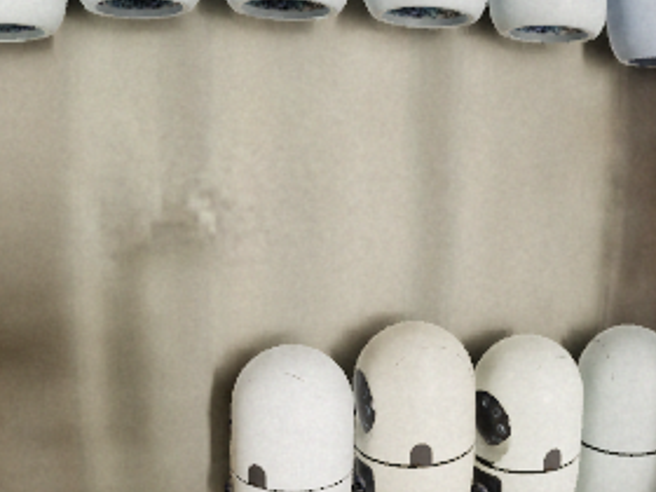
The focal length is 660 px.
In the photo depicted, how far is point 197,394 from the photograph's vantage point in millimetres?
377

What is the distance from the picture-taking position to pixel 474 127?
14.77 inches

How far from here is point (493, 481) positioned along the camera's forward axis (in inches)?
13.57

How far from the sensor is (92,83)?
1.134 ft

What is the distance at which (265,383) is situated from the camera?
1.054 ft

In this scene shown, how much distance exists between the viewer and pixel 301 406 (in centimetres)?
31.5

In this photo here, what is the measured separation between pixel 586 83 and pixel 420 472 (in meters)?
0.254

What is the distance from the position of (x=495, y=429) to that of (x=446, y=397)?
0.045m

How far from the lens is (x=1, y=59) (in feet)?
1.110

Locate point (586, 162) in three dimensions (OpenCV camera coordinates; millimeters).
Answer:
(161, -55, 387)

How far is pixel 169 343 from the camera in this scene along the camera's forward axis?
37.4 centimetres

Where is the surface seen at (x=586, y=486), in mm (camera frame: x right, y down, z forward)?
(162, 142, 363)

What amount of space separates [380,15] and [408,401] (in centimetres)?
19.9

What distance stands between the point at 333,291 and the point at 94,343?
0.471ft

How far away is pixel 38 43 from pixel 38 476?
0.269m

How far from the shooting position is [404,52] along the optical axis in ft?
1.216

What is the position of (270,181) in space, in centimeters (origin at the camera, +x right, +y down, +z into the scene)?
(-3.2, -3.7, 36.9)
